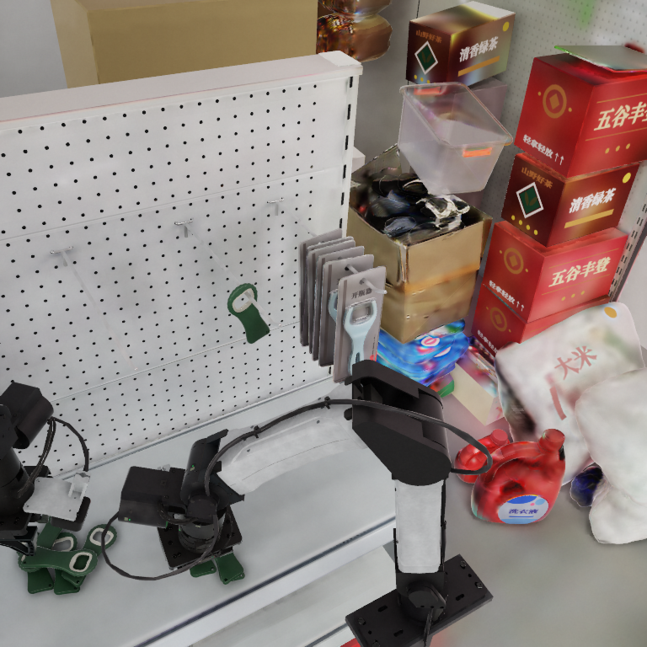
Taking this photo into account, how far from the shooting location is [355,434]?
0.682 meters

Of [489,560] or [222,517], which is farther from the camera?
[489,560]

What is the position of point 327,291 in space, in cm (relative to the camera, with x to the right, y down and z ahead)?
(0.5, -4.3, 90.3)

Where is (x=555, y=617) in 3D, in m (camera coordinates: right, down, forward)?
(0.671, 0.851, 1.904)

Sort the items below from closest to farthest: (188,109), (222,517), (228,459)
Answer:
(228,459) → (222,517) → (188,109)

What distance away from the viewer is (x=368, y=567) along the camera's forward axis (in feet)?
4.422

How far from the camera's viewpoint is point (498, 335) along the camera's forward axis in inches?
94.49

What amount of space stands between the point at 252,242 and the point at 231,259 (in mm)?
44

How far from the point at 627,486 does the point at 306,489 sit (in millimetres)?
1338

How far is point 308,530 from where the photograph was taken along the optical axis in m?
1.068

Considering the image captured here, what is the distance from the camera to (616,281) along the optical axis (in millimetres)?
2333

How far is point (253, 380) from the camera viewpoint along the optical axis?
1.248 metres

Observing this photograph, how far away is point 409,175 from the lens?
2223 mm

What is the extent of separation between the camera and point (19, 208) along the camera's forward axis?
0.834 m

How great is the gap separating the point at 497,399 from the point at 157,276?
1.683 metres

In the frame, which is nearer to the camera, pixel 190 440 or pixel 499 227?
pixel 190 440

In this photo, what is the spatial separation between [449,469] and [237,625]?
0.751m
